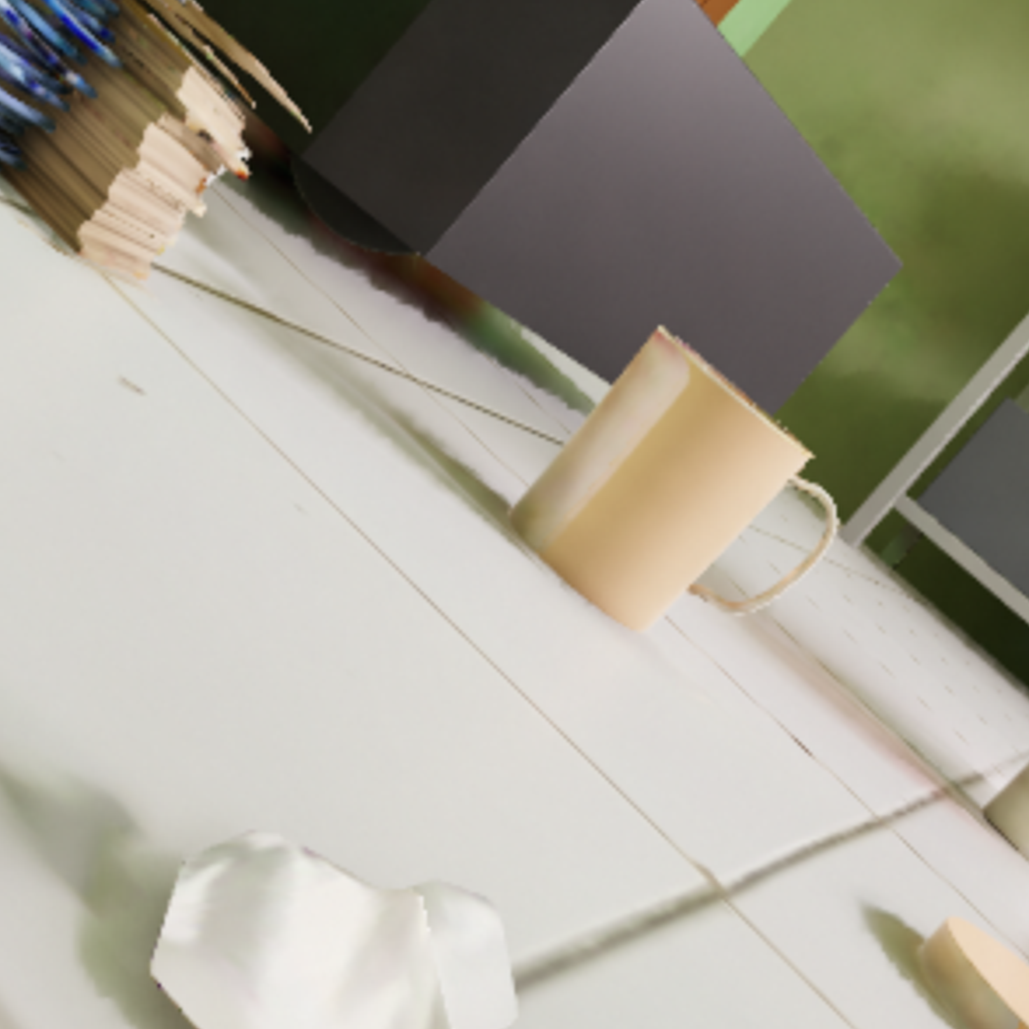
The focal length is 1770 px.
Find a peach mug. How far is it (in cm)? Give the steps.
Position in the image: (666, 505)
Edge pixels: (581, 426), (782, 594)
Span in the image = √((782 − 581)² + (594 − 426)²) = 262 px
Physical span ≈ 10.7 cm
Distance from the camera = focal length × physical span / span in the image = 1770 × 10.7 / 262 = 72.3 cm
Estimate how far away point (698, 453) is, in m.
0.687
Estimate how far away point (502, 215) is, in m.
0.994
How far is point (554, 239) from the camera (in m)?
1.043
